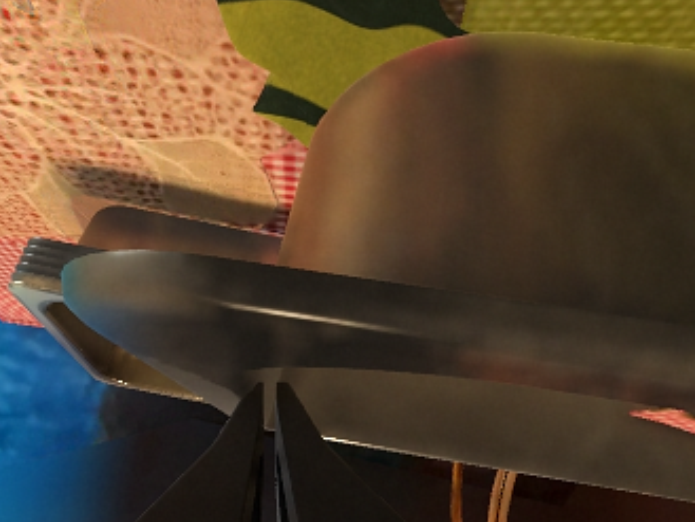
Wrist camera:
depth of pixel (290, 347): 43 mm
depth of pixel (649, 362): 35 mm
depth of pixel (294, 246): 73 mm
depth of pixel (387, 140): 70 mm
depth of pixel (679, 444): 287 mm
